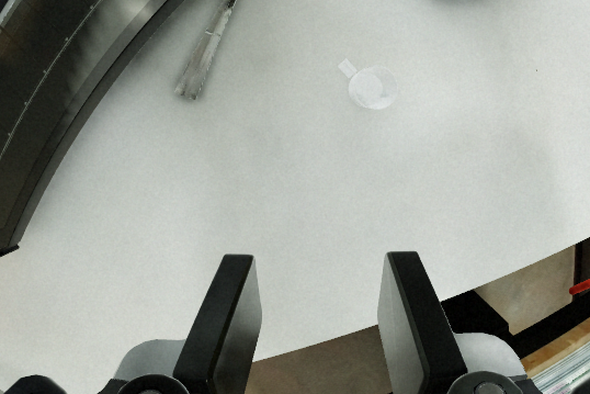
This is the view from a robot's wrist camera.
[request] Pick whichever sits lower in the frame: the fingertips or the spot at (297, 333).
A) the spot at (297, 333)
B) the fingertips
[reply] A
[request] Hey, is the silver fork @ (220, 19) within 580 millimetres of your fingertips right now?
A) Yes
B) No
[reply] A
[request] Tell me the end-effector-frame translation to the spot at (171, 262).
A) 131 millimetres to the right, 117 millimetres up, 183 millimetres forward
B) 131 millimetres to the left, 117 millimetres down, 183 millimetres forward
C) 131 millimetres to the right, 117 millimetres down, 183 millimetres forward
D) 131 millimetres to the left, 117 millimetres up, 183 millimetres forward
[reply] B
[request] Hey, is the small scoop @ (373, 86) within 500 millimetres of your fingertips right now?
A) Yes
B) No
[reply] A
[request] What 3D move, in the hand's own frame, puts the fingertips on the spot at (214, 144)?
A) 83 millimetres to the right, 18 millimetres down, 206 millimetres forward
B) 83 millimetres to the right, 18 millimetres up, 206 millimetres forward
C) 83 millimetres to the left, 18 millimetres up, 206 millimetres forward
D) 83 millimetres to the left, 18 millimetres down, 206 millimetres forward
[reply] D
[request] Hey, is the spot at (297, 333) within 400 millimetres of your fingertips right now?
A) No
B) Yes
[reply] B
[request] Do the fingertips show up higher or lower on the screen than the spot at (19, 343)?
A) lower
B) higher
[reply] B
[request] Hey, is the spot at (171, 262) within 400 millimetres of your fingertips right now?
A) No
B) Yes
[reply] B
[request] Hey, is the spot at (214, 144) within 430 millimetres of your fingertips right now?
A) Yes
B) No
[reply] A
